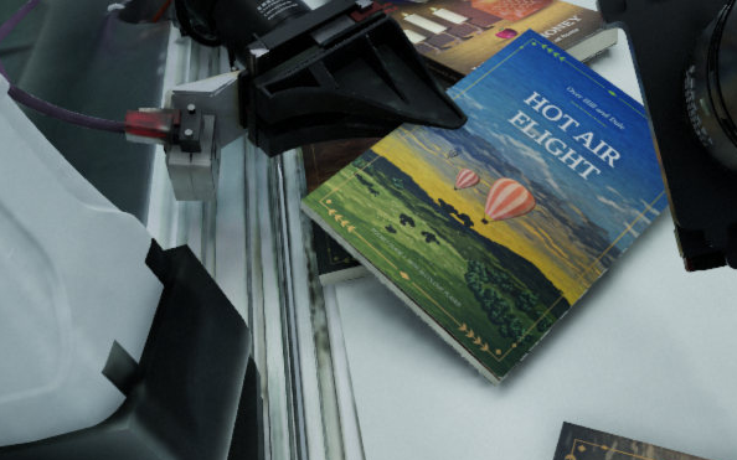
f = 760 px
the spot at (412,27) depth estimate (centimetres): 63.0
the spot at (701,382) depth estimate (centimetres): 37.1
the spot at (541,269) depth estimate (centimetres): 41.3
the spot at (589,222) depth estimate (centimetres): 43.3
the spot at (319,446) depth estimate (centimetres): 39.7
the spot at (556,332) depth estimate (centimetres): 40.6
